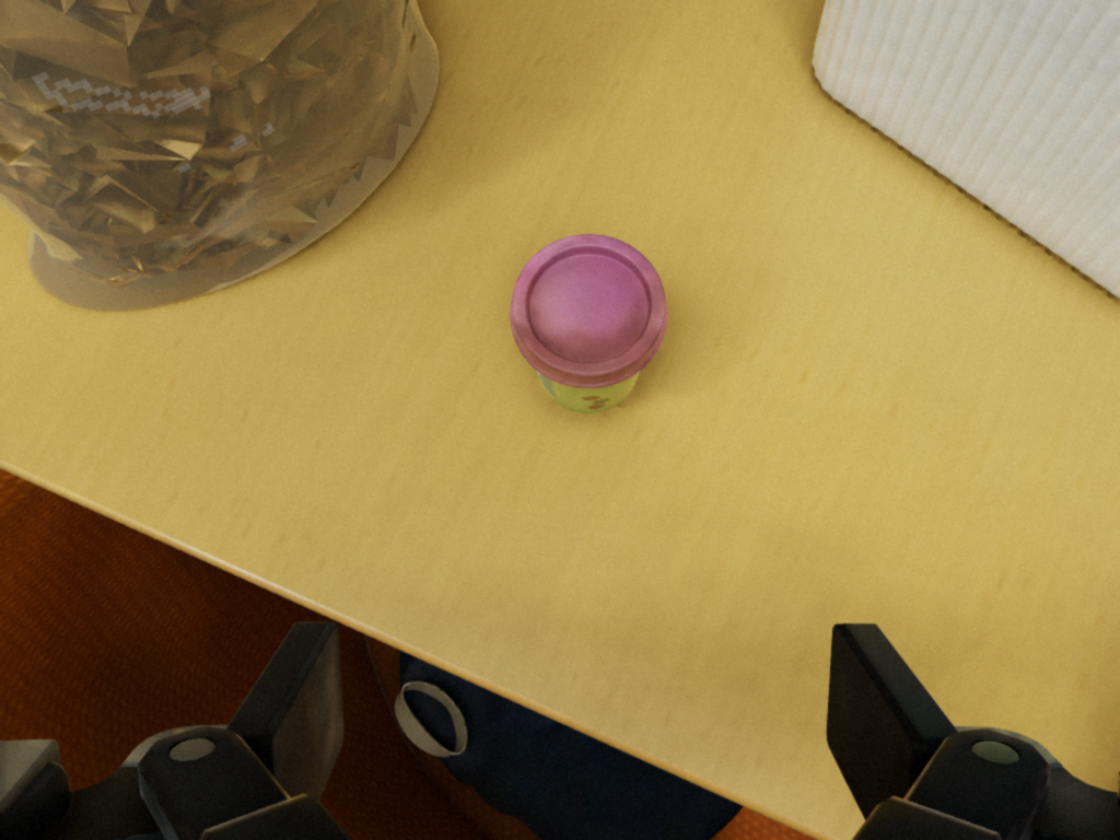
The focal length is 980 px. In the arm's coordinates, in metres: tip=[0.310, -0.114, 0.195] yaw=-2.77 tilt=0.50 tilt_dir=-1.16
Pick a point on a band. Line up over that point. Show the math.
Band: pixel (415, 730)
Going straight down, the gripper lands at: (583, 681)
Error right in the image ≈ -0.097 m
Error up in the image ≈ -0.018 m
Image right, in the arm's axes = (cos(yaw), sin(yaw)) = (cos(-2.77), sin(-2.77)) = (-0.932, -0.363)
Image up, in the arm's axes = (-sin(yaw), cos(yaw)) = (0.363, -0.932)
Move = error right × image right + error up × image up = -0.097 × (-0.932, -0.363) + (-0.018) × (0.363, -0.932) = (0.084, 0.052) m
Target = tip + move = (0.310, -0.114) + (0.084, 0.052) = (0.394, -0.062) m
Length of the move = √(0.084² + 0.052²) = 0.099 m
Lined up already (within 0.02 m)? 0.099 ≥ 0.02, so no
